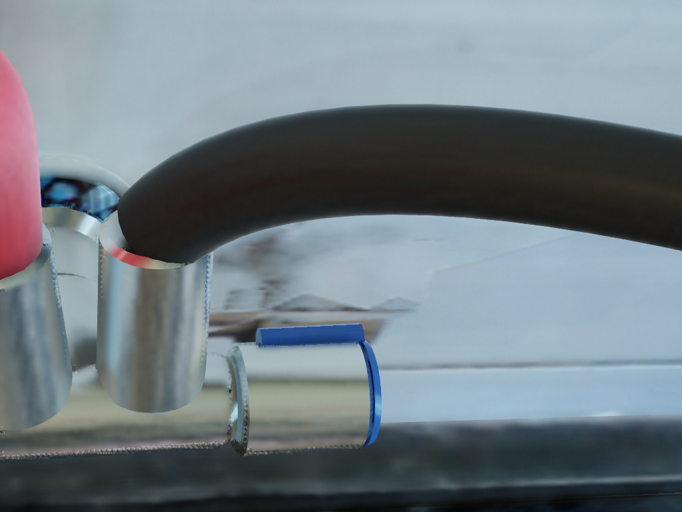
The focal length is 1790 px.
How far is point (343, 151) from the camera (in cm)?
32.6
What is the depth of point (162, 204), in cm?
34.4
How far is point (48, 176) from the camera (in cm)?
39.8
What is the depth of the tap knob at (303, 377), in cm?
38.7
